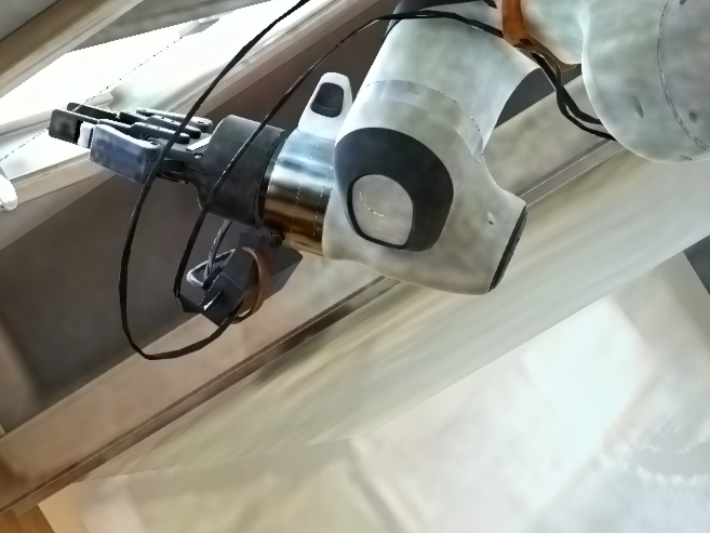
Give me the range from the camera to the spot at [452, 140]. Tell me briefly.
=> About 5.9 feet.
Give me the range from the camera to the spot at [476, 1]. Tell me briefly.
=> About 6.0 feet.
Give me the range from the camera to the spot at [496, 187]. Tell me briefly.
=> About 6.1 feet.
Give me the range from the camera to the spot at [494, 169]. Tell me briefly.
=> About 8.5 feet.
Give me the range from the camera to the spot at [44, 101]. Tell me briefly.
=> About 7.0 feet.
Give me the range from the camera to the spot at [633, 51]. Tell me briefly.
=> About 5.4 feet.
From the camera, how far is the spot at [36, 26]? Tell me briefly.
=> Estimated at 5.0 feet.
